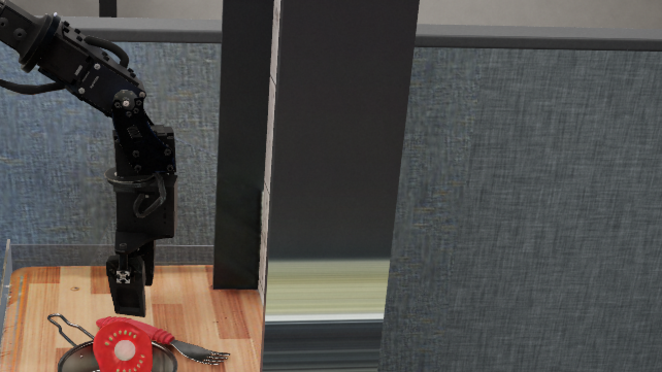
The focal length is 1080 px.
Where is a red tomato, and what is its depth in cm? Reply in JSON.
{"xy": [117, 347], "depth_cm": 91.8}
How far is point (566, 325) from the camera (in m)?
1.35
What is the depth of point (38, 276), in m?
1.13
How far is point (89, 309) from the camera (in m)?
1.07
